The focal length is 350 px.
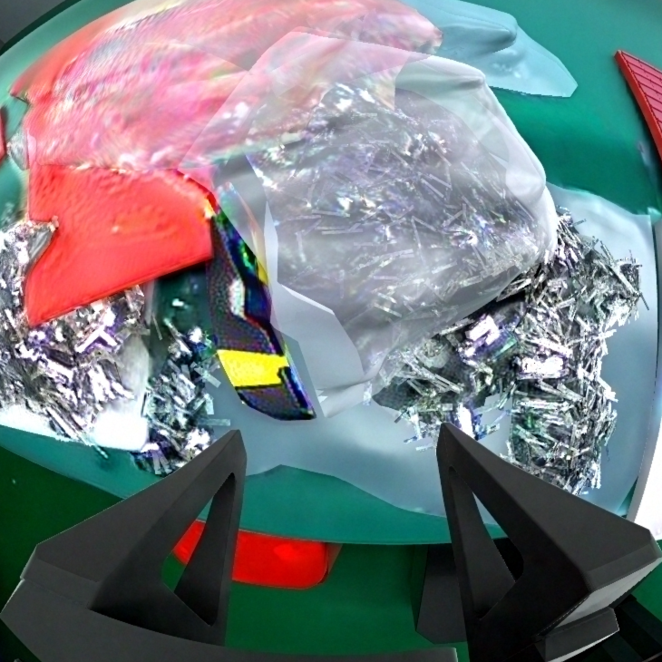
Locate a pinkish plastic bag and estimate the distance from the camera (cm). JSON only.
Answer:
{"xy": [87, 90], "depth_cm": 21.1}

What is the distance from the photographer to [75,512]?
1084mm

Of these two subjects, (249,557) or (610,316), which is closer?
(610,316)

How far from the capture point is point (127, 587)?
0.133ft

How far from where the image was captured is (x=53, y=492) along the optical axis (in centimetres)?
110.7

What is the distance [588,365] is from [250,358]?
25.2 cm

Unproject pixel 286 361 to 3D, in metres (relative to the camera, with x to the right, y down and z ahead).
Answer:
(-0.030, 0.021, 0.235)

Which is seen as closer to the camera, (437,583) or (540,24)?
(540,24)

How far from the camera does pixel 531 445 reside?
8.50 inches

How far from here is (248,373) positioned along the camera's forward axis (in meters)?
0.237

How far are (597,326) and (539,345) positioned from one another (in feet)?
0.229

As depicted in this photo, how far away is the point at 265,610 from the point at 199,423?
1.177m

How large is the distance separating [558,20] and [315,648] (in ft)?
5.837

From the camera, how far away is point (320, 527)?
23.7 cm

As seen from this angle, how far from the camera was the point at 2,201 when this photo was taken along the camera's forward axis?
1.101 feet

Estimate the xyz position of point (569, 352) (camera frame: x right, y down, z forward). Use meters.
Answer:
(0.174, 0.016, 0.213)

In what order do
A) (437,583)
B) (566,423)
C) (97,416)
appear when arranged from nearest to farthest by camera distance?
(566,423), (97,416), (437,583)

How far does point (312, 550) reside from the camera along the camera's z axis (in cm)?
54.5
